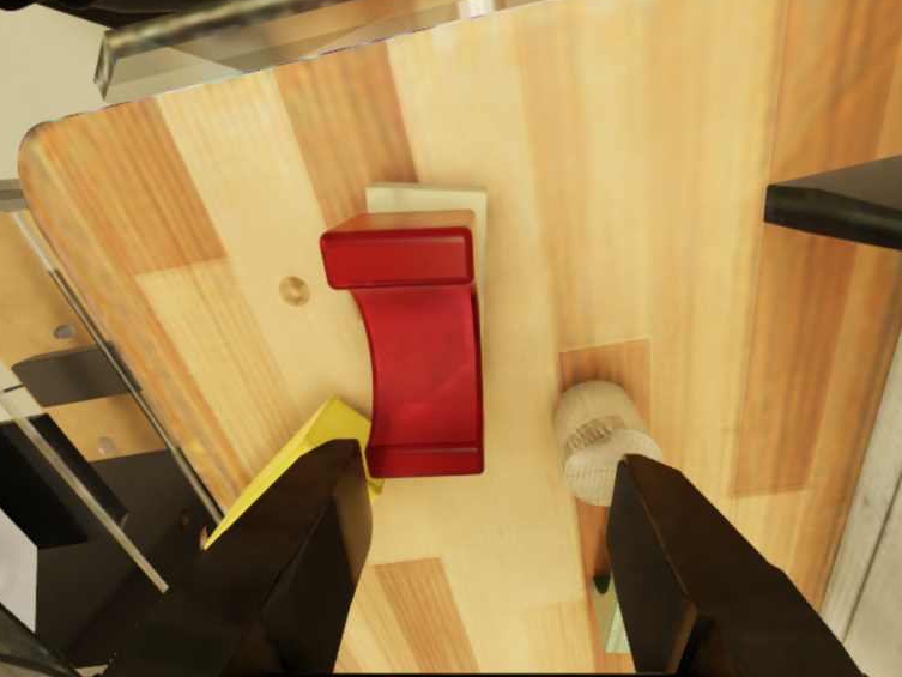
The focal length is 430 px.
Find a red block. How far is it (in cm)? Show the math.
Location: (433, 289)
Edges: (396, 212), (409, 477)
Apparent size = √((409 - 396)² + (477 - 212)²) = 265 px
True size ≈ 6.2 cm
Distance = focal length × true size / apparent size = 430 × 6.2 / 265 = 10.1 cm
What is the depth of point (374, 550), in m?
0.184
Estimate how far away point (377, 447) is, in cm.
10.6
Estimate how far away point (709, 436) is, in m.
0.156
